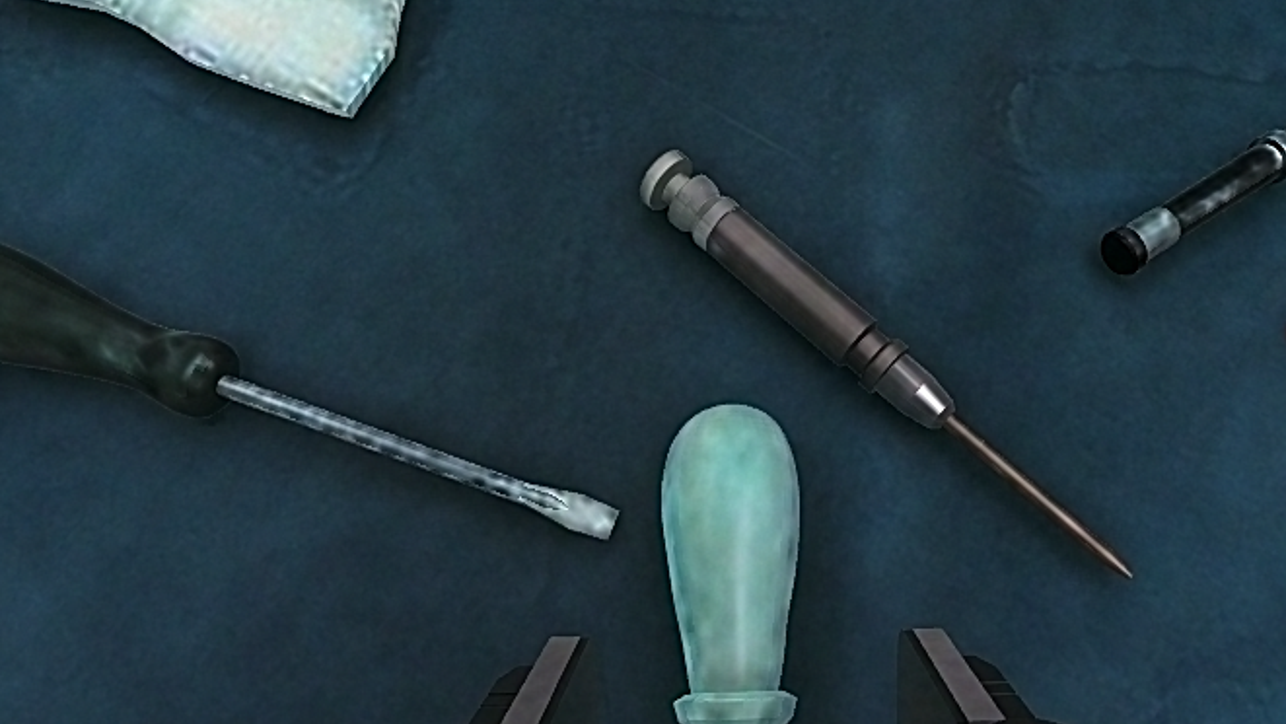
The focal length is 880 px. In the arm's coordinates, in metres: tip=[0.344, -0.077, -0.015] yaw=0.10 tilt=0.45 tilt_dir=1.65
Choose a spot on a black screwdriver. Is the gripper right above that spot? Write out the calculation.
Black screwdriver: pixel (78, 333)
Spot straight below the gripper: (744, 697)
Error right in the image ≈ -0.156 m
Error up in the image ≈ 0.089 m
Image right, in the arm's axes = (cos(yaw), sin(yaw)) = (cos(0.10), sin(0.10)) = (0.995, 0.100)
Image up, in the arm's axes = (-sin(yaw), cos(yaw)) = (-0.100, 0.995)
Move = error right × image right + error up × image up = -0.156 × (0.995, 0.100) + 0.089 × (-0.100, 0.995) = (-0.164, 0.073) m
New position = tip + move = (0.344, -0.077) + (-0.164, 0.073) = (0.180, -0.004) m
Distance to move = √((-0.164)² + 0.073²) = 0.180 m
Lined up (within 0.02 m)? 0.180 ≥ 0.02, so no
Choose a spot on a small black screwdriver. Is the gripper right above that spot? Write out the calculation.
Small black screwdriver: pixel (1181, 215)
Spot straight below the gripper: (744, 697)
Error right in the image ≈ 0.122 m
Error up in the image ≈ 0.122 m
Image right, in the arm's axes = (cos(yaw), sin(yaw)) = (cos(0.10), sin(0.10)) = (0.995, 0.100)
Image up, in the arm's axes = (-sin(yaw), cos(yaw)) = (-0.100, 0.995)
Move = error right × image right + error up × image up = 0.122 × (0.995, 0.100) + 0.122 × (-0.100, 0.995) = (0.109, 0.134) m
New position = tip + move = (0.344, -0.077) + (0.109, 0.134) = (0.453, 0.057) m
Distance to move = √(0.109² + 0.134²) = 0.173 m
Lined up (within 0.02 m)? 0.173 ≥ 0.02, so no
